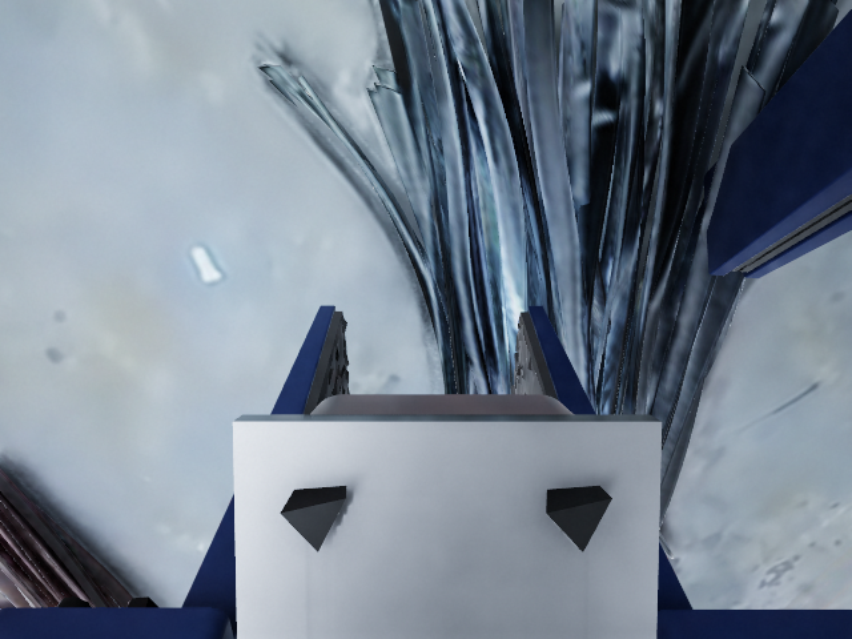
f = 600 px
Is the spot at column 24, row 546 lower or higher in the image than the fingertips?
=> In the image, the spot at column 24, row 546 appears lower than the fingertips.
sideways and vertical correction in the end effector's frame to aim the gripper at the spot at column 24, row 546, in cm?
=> Move 13.9 cm left and 8.5 cm down.
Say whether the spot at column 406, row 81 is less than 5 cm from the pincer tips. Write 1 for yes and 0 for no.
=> 0
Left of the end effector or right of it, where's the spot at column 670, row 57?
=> Confirmed: right.
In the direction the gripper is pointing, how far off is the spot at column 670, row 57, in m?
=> The spot at column 670, row 57: 0.010 m.
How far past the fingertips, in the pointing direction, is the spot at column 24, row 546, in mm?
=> 15 mm.
